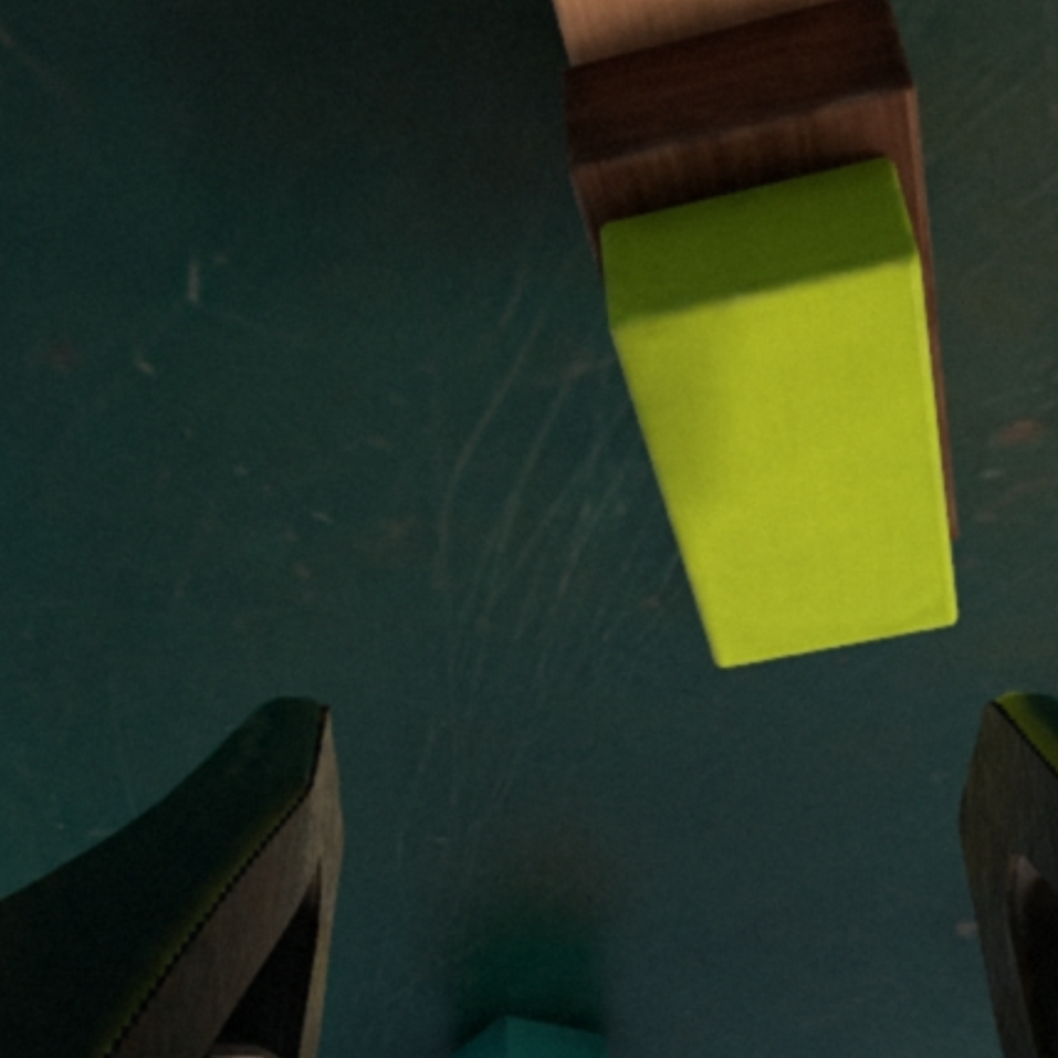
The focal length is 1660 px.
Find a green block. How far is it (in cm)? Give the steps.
Position in the image: (725, 391)
Edges: (650, 454), (934, 386)
Size in pixels = √((934 - 650)² + (454 - 386)²) = 292 px
Actual size ≈ 2.4 cm
Distance from the camera = focal length × actual size / size in pixels = 1660 × 2.4 / 292 = 13.6 cm
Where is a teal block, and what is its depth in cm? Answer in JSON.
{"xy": [517, 1049], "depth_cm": 39.9}
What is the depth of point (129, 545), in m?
0.26
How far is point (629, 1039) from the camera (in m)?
0.42
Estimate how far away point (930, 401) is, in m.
0.14
